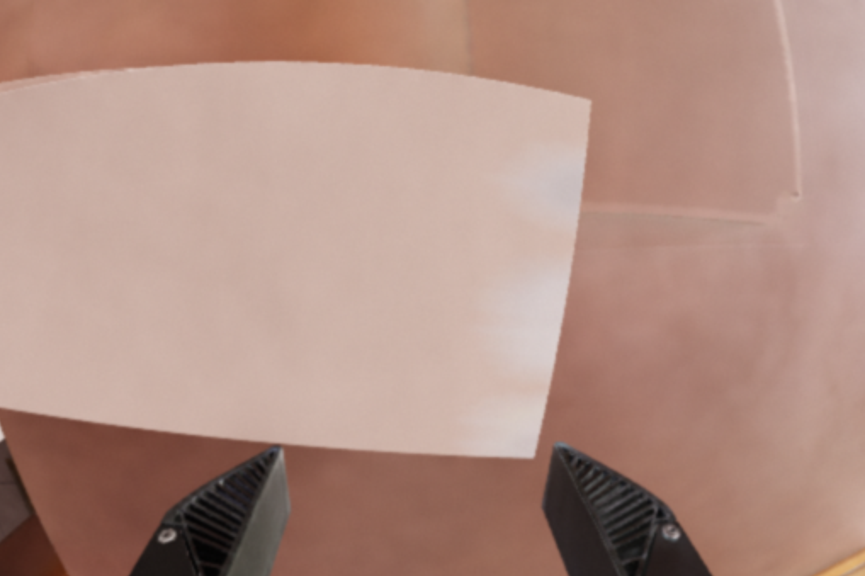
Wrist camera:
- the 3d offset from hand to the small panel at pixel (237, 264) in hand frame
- Looks like 6.6 cm to the left, 6.5 cm up and 2.3 cm forward.
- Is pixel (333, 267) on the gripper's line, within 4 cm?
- No
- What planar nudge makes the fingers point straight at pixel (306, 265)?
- It needs 4.0 cm to the left and 6.3 cm up.
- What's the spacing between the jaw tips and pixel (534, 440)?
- Around 5.8 cm to pixel (534, 440).
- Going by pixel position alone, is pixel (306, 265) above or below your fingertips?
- In the photo, pixel (306, 265) is above the fingertips.
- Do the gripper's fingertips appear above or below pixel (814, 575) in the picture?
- In the picture, the gripper's fingertips are above pixel (814, 575).
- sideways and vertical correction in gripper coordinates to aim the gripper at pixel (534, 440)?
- The sideways and vertical offset from the gripper's axis to pixel (534, 440) is 5.1 cm to the right and 1.0 cm down.
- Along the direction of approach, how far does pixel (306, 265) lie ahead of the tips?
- Around 2.4 cm to go.
